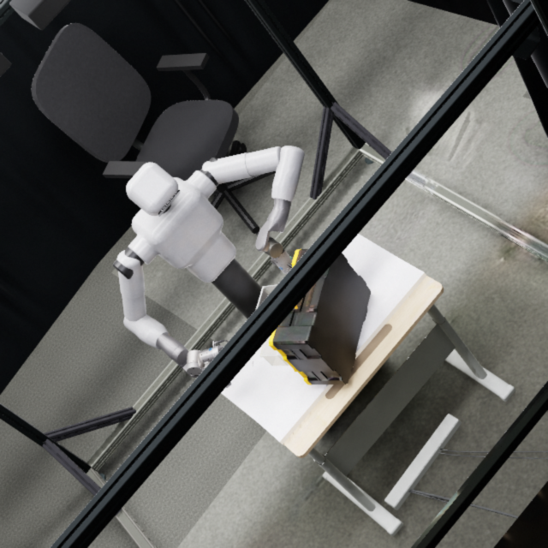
What distance is point (338, 118) from the camera at?
18.3 ft.
Distance from camera to point (50, 437) minus distance to point (385, 281): what is it?
3.0 ft.
Point (354, 98) — depth?
20.2 ft.
When you look at this photo, can you tell me which of the two, point (231, 543) or point (165, 359), is positioned farther away from the camera that took it?
Point (165, 359).
